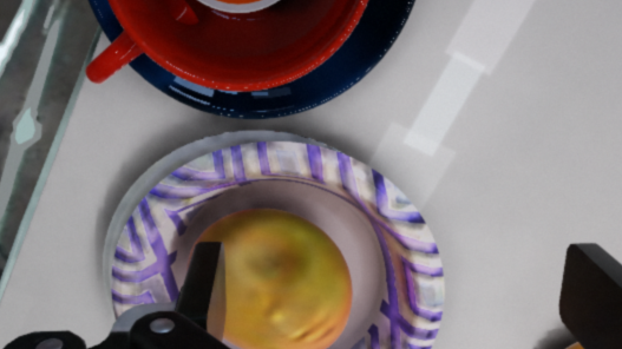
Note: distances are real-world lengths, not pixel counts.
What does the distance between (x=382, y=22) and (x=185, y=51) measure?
0.083 meters

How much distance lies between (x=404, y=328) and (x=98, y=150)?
166 millimetres

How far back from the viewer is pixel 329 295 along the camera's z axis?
0.813 feet

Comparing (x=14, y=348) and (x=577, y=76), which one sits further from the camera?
(x=577, y=76)

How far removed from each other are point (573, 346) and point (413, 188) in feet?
0.389

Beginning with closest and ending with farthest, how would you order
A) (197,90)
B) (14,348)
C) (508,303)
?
(14,348)
(197,90)
(508,303)

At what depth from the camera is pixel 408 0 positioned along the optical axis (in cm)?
25.0

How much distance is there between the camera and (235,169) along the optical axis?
0.848 ft

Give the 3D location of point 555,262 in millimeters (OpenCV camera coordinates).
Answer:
(123, 44, 318)

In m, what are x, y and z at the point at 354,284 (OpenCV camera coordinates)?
(0.022, 0.056, 0.314)

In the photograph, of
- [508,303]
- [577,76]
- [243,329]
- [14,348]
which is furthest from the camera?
[508,303]

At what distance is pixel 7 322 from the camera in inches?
12.51

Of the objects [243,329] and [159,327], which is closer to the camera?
[159,327]

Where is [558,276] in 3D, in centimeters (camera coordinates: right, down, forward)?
(12.6, 5.2, 32.1)

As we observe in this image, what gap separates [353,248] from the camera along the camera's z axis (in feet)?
1.009

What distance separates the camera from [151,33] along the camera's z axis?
217 millimetres

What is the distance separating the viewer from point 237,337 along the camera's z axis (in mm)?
249

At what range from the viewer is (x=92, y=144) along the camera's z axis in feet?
0.942

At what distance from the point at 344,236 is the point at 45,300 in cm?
15.7

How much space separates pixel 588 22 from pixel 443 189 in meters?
0.097

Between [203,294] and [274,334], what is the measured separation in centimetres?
12.3

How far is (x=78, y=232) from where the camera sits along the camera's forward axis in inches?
11.90

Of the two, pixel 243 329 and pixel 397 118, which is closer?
pixel 243 329
